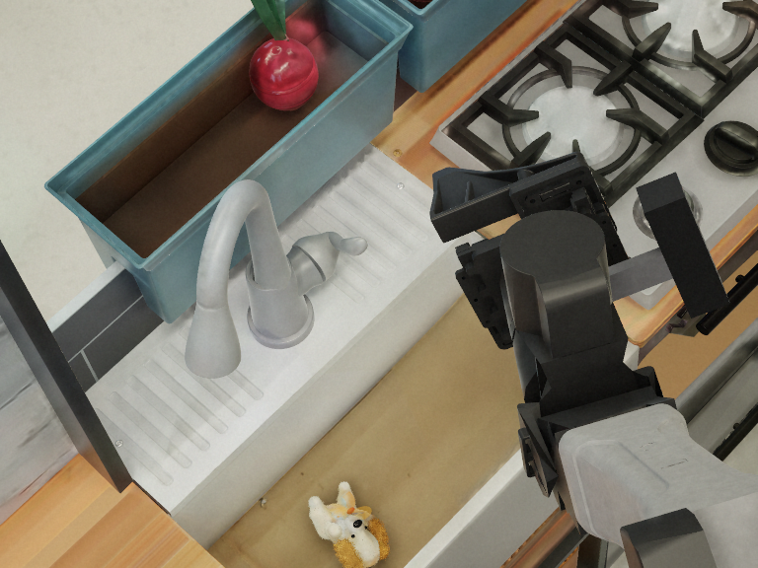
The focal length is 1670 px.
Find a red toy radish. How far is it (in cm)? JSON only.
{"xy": [282, 85], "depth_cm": 117.9}
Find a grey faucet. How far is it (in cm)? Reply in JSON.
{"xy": [203, 338], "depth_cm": 107.7}
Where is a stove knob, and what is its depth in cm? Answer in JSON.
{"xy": [739, 138], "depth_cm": 127.0}
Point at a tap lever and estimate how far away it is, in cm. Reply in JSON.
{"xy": [321, 248], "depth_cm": 121.8}
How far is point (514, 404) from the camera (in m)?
1.308
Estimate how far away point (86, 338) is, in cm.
119.9
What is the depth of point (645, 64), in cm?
132.3
